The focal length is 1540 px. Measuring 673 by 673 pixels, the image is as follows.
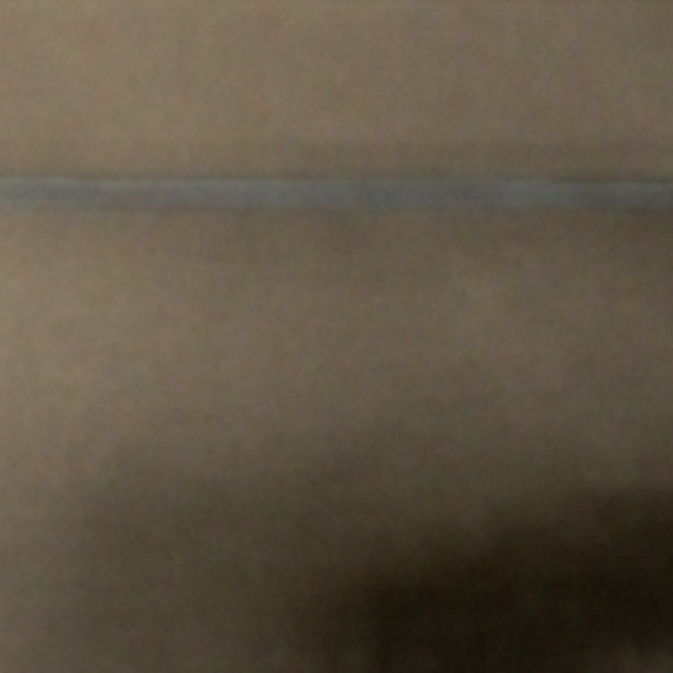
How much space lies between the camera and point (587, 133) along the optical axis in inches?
3.16

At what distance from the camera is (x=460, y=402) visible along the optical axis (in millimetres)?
183

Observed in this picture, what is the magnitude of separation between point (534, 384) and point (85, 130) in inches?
4.41

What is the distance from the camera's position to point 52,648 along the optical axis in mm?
183

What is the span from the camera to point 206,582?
0.183 m

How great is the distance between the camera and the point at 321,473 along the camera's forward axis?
18.3cm

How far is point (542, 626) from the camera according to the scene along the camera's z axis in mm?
186

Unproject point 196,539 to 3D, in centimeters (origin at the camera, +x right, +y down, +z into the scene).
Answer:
(-1.6, 2.4, 18.3)

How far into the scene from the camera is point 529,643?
18.6 cm

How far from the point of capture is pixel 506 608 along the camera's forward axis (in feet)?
0.609

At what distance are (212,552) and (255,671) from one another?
1.5 centimetres

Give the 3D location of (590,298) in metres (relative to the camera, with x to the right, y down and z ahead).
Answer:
(0.030, -0.005, 0.183)

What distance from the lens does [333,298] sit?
0.182 meters

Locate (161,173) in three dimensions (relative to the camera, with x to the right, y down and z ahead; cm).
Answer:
(-0.9, -0.9, 8.0)
